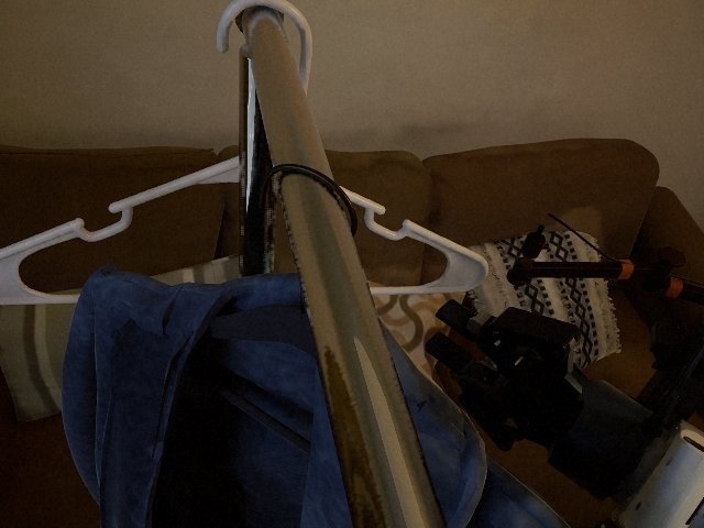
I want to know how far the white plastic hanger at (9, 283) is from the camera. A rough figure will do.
Around 17 in.
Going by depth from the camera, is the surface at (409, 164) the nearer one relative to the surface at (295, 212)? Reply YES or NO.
NO.
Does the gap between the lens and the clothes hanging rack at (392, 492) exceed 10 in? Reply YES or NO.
NO.
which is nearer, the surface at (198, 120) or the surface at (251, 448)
The surface at (251, 448), by the look of it.
